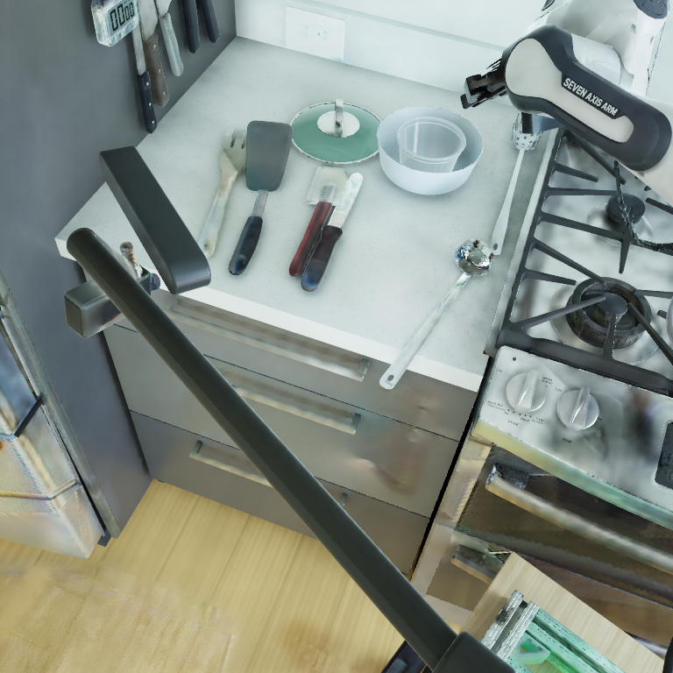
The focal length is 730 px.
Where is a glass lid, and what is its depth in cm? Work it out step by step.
Location: (322, 123)
Edges: (333, 164), (337, 99)
Apparent size = sqrt((337 - 333)^2 + (164 - 99)^2) = 65 px
Physical size: about 11.6 cm
Distance = focal length * physical size / apparent size = 730 * 11.6 / 65 = 130.3 cm
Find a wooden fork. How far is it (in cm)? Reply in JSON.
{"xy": [206, 243], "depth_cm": 111.3}
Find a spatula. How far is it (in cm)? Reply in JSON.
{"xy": [262, 163], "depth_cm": 120.8}
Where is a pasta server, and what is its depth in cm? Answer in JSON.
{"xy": [500, 233], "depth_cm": 116.5}
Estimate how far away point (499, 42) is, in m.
1.321
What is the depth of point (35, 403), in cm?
124.6
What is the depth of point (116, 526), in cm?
172.9
